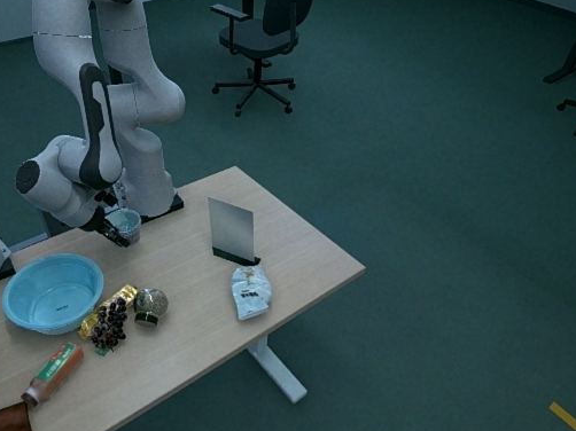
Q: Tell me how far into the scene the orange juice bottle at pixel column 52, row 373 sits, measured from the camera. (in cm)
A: About 95.4 cm.
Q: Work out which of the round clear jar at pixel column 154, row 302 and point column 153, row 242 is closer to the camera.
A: The round clear jar at pixel column 154, row 302.
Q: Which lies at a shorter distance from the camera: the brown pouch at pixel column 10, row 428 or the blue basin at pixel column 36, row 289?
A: The brown pouch.
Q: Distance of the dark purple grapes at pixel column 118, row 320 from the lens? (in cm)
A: About 106.0 cm.
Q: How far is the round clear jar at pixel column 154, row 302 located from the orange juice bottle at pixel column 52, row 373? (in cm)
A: About 25.8 cm.
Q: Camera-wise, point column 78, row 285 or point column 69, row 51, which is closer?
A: Point column 69, row 51.
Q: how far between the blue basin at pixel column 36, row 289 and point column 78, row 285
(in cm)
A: About 10.0 cm.
